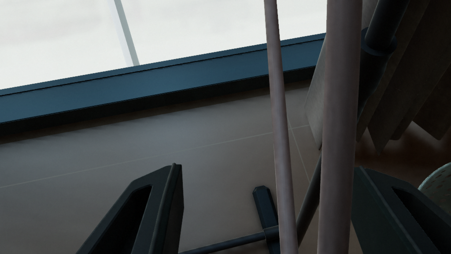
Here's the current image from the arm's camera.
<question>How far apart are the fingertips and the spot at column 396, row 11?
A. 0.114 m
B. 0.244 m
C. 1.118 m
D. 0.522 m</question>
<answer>B.</answer>
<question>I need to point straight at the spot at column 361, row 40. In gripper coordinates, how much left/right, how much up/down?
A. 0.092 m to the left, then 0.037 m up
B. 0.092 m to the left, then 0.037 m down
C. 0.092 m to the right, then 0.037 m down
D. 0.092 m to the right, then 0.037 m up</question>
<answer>C.</answer>
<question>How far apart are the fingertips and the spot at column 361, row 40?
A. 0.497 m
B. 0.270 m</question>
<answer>B.</answer>
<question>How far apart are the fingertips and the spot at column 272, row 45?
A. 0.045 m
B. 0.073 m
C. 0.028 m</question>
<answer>A.</answer>
